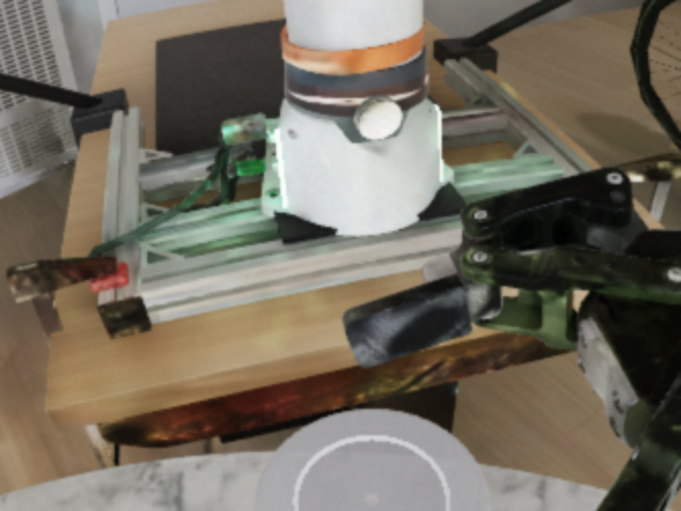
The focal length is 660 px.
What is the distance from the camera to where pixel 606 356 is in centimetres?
15.9

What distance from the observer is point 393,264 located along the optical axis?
0.576m

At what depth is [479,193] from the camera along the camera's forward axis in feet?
2.131

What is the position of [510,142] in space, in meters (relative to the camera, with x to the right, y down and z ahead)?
(0.202, -0.140, 0.770)

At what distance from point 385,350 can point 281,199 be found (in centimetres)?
42.2

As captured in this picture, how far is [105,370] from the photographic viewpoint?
510 millimetres

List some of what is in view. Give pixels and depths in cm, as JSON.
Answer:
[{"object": "clear plastic container", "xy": [332, 509], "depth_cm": 21.5}]

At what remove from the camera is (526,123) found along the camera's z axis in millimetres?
748

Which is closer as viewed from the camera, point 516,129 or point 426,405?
point 426,405

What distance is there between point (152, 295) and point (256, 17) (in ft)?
2.953

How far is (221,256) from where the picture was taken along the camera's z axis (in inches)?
21.99

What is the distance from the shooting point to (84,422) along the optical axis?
49.8 centimetres

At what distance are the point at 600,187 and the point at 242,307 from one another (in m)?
0.405

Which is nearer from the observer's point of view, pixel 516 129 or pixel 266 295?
pixel 266 295

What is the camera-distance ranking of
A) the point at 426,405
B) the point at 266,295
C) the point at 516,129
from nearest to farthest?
the point at 266,295 < the point at 426,405 < the point at 516,129

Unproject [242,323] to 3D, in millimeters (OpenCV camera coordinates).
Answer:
(-83, 57, 546)

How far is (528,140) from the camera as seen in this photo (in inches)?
28.22

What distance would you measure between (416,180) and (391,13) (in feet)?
0.513
